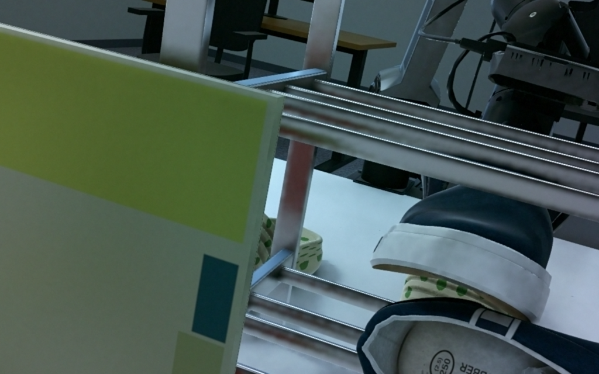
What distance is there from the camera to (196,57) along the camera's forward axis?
0.342m

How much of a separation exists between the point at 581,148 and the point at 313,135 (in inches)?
7.88

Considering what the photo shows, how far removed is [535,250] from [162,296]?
0.586 feet

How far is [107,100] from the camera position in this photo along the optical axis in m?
0.333

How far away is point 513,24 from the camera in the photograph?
0.664m

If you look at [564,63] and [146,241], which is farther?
[564,63]

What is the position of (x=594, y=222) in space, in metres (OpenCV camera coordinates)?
(0.521, 0.063, 1.350)

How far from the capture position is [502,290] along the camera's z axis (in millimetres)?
343

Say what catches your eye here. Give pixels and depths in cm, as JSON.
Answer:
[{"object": "silver metal shoe rack", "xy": [340, 124], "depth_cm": 42.4}, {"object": "dark blue shoe", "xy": [462, 245], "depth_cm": 34.5}]

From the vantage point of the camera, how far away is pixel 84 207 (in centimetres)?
35.0

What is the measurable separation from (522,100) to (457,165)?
0.276 m

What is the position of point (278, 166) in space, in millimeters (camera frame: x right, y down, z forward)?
(-32, -30, 1140)

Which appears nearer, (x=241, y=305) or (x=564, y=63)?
(x=241, y=305)

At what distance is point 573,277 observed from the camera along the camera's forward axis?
909mm

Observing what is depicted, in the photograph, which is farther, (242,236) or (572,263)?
(572,263)

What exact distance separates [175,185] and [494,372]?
19.0 centimetres

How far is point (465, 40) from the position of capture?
566mm

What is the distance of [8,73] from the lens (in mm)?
349
